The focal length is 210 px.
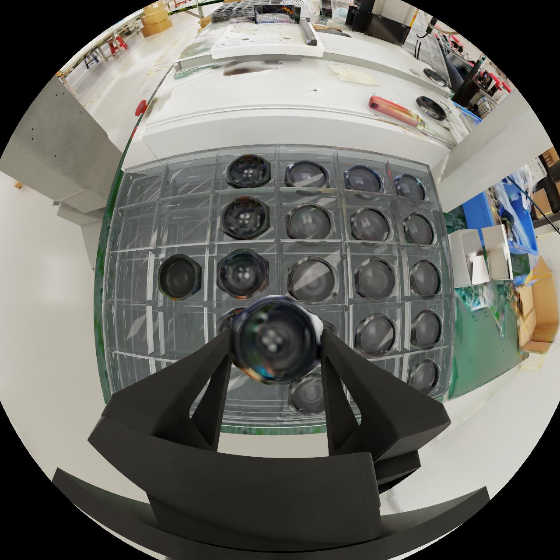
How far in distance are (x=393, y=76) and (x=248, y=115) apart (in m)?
0.283

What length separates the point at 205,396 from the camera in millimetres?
87

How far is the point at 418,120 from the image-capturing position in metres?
0.161

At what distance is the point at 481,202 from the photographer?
0.850 feet

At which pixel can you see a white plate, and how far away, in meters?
(288, 45), 0.150 meters

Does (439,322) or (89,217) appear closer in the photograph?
(439,322)

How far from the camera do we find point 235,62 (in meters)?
0.190

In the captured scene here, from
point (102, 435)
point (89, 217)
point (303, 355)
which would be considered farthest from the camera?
point (89, 217)

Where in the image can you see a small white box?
[467,247]

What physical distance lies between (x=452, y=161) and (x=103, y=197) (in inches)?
28.74

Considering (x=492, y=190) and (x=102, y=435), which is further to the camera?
(x=492, y=190)

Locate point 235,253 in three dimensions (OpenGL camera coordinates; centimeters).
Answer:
(-4.4, 2.6, -20.3)

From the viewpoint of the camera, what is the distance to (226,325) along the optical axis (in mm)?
203

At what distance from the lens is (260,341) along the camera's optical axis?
0.378 ft

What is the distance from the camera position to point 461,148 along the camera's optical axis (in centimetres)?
15.7

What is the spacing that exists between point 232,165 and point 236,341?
0.202m

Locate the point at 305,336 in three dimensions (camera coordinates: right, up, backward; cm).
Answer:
(1.5, -3.2, -11.6)

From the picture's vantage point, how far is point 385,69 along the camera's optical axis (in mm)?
188

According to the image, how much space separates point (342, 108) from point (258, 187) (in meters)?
0.138

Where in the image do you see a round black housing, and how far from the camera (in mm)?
(239,214), 216 mm
